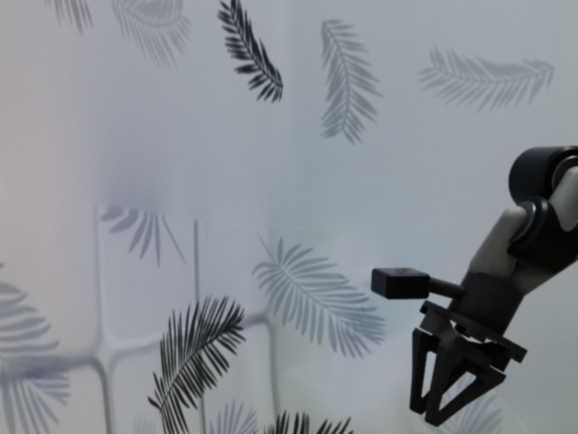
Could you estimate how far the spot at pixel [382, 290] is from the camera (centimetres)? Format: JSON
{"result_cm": 62.7}

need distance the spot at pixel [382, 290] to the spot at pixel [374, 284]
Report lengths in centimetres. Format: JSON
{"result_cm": 2.0}

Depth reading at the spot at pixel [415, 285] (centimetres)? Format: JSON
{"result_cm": 62.4}

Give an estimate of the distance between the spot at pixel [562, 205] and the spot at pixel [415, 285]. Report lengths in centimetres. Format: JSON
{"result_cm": 14.3}

